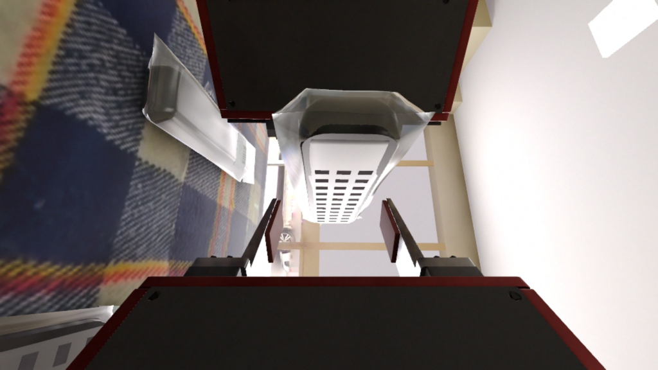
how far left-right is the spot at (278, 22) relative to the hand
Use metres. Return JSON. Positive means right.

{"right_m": -0.032}

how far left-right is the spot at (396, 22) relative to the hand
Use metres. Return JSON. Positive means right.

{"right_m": 0.038}

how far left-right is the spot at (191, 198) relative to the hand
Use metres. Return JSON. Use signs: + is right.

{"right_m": -0.127}

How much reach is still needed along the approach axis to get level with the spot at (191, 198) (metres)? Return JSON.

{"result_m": 0.039}

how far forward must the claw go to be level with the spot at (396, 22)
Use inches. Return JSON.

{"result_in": 0.4}

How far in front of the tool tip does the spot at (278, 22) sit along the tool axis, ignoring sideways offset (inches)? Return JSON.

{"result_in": 0.4}

